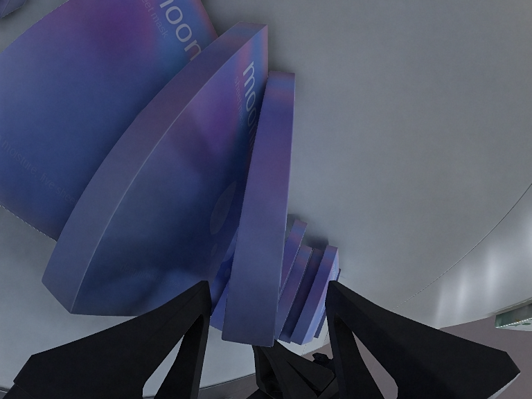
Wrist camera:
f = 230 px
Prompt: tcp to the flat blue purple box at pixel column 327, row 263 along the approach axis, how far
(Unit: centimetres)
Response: ~20.9 cm.

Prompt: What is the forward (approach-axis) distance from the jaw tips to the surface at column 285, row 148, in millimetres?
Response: ~36 mm.

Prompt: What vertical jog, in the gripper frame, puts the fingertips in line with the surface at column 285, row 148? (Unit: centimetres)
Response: Up by 5.6 cm.

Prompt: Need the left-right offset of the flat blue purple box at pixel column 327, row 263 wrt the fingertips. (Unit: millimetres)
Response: Right by 91 mm.

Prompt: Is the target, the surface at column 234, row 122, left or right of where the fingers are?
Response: Left.

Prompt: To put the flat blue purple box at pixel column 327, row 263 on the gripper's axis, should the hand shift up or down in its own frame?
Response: Down.

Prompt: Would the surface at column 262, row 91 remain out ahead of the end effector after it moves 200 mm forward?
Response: No.

